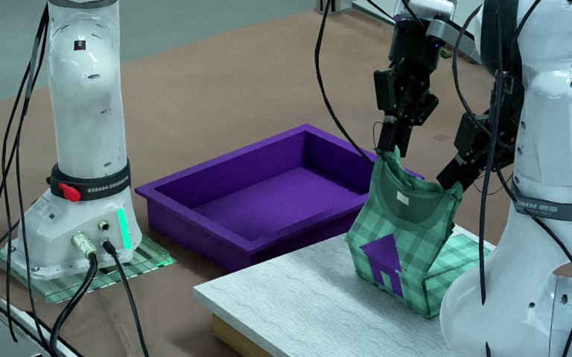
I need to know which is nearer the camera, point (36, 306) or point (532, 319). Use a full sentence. Of point (36, 306) and point (532, 319), the lower depth value goes to point (532, 319).
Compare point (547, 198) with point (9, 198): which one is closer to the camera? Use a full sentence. In the depth comparison of point (547, 198) and point (9, 198), the closer one is point (547, 198).
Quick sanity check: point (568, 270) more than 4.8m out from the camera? no
